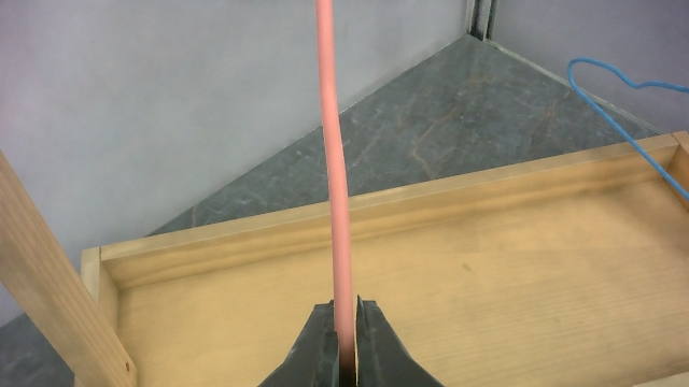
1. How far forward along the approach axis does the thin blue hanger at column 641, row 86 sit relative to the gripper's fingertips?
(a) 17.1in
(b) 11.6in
b
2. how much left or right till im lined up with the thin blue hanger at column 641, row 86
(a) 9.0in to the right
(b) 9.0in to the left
a
